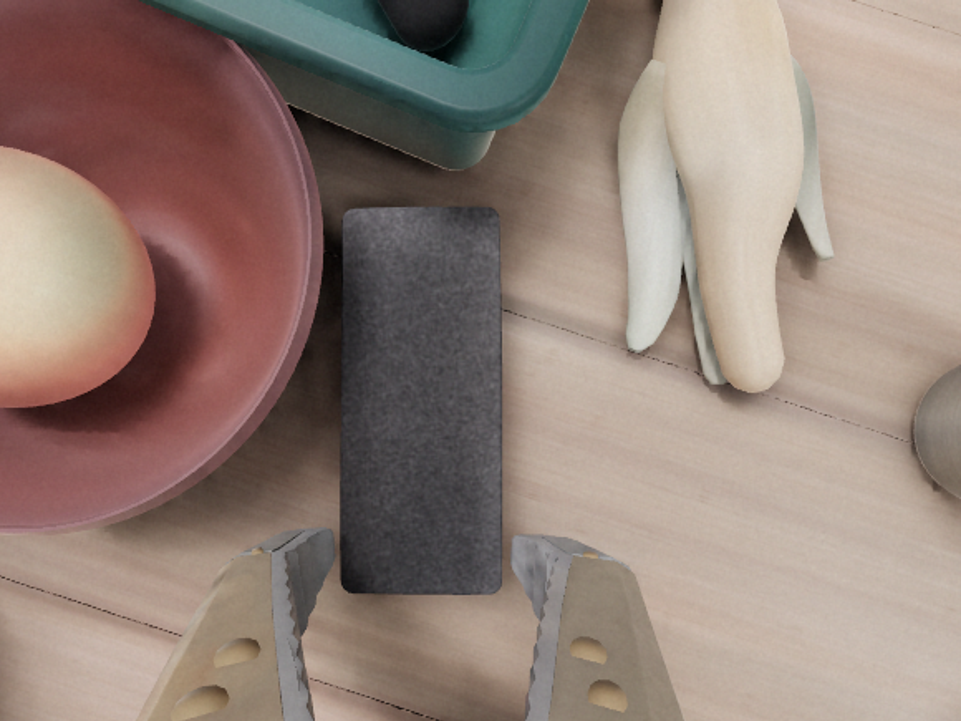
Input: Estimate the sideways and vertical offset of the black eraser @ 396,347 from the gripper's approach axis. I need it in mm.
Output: 7 to the left, 53 up
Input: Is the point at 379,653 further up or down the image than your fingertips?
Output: down
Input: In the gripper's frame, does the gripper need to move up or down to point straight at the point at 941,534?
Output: down
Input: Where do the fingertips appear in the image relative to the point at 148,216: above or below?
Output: below
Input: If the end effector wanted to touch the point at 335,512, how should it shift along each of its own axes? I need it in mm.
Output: 31 to the left, 11 down, 34 forward
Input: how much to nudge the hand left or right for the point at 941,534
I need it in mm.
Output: 191 to the right
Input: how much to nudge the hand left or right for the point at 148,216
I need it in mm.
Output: 98 to the left
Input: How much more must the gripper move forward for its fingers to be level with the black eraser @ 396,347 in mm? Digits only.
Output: 29
